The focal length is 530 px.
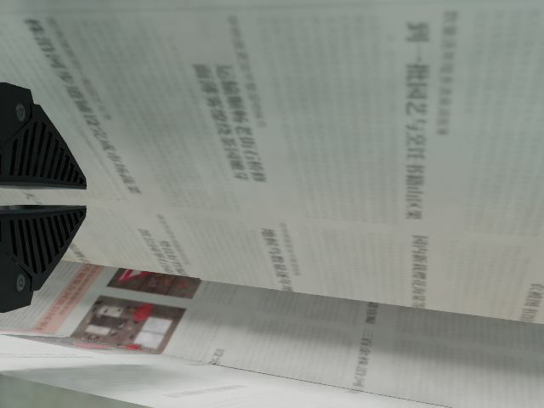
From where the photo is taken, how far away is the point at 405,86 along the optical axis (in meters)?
0.169

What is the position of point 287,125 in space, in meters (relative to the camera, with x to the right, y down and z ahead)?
(0.006, -0.029, 0.196)

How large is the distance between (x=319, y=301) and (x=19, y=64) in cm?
24.9

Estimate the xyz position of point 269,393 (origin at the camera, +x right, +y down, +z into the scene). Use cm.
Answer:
(-0.1, 8.3, 23.3)

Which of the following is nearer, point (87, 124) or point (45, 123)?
point (45, 123)

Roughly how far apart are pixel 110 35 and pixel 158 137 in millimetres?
49

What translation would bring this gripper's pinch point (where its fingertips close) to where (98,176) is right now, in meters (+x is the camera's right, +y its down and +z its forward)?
(0.001, -0.011, 0.054)

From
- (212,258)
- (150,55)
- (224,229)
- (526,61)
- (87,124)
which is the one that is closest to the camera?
(526,61)

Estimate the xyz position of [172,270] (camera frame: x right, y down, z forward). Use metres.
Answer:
(-0.060, 0.040, 0.317)

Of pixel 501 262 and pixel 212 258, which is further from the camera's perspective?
pixel 212 258

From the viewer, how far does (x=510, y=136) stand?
0.174 metres

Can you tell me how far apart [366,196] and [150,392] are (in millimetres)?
111

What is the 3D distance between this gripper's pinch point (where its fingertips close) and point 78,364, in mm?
77

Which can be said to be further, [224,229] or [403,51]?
[224,229]

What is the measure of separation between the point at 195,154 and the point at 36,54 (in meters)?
0.071

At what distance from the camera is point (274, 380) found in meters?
0.299

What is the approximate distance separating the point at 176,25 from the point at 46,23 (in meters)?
0.050

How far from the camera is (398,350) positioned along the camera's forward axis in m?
0.336

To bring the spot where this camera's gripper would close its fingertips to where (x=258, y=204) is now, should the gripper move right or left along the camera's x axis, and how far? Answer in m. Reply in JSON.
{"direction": "right", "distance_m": 0.079}

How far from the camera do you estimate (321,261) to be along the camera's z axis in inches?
10.47

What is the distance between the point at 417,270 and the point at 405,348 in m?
0.106

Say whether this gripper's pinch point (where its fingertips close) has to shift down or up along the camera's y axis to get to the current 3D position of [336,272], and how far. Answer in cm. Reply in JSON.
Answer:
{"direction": "down", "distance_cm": 3.8}

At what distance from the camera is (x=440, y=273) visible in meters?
0.248

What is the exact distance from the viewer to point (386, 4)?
5.85 inches

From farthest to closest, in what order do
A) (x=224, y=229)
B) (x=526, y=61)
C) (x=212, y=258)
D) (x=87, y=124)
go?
(x=212, y=258), (x=224, y=229), (x=87, y=124), (x=526, y=61)

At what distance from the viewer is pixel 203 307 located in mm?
388

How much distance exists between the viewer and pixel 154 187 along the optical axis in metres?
0.251
